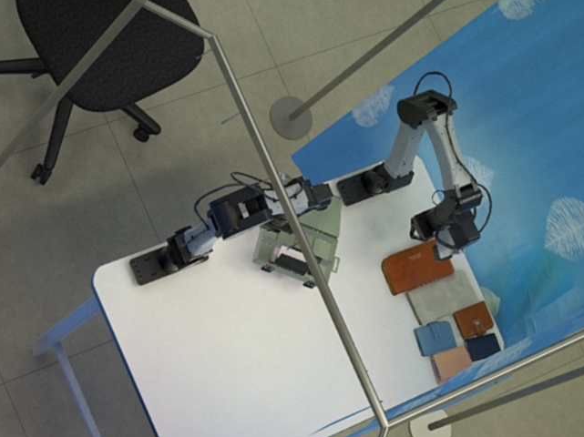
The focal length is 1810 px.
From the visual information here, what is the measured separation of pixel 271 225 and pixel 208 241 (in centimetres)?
25.2

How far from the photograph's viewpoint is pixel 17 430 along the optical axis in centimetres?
493.1

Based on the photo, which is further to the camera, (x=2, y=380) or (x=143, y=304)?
(x=2, y=380)

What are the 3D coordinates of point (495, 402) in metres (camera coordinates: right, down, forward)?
(0.570, 0.518, 5.085)

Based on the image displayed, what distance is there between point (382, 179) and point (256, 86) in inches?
41.24

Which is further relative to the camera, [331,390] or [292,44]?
[292,44]

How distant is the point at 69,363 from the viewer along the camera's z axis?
4.865 m

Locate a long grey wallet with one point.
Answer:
[447,298]

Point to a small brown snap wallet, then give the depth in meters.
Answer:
(476, 320), 4.728 meters

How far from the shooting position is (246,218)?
4.063m

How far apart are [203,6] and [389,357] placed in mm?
1459

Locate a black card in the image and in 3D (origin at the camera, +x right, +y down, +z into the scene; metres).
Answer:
(280, 262), at (-0.029, 0.109, 4.456)

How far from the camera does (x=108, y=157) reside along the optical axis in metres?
5.268

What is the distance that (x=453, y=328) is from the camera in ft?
15.471

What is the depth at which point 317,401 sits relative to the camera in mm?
4497

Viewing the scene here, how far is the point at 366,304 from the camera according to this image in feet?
15.191

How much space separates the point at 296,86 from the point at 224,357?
1397mm

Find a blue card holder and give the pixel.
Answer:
[435, 337]

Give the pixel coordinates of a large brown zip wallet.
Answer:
[411,260]

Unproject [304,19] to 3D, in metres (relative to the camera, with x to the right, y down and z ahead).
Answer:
(0.040, -0.624, 5.675)

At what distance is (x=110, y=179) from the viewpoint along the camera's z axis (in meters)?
5.251

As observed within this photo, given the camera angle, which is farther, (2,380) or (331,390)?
(2,380)
